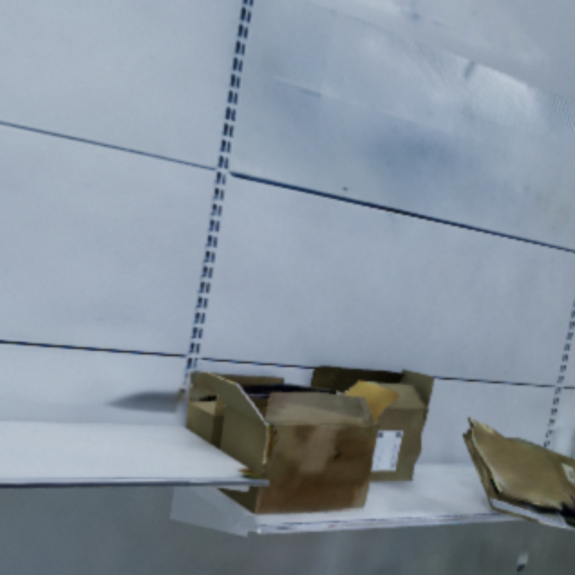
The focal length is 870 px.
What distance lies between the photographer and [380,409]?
4.421ft

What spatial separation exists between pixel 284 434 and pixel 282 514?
123mm

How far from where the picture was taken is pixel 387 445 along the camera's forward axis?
1.515 m

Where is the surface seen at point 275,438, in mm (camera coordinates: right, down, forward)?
(-16, 221, 1236)

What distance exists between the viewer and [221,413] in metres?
1.350

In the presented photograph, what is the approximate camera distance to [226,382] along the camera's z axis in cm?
125.0

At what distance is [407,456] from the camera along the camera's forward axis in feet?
5.059

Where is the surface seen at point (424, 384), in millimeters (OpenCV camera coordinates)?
(252, 184, 1580)

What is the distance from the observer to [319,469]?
4.211 feet

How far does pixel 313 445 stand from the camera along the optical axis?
1272 millimetres

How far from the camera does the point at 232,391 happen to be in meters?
1.262
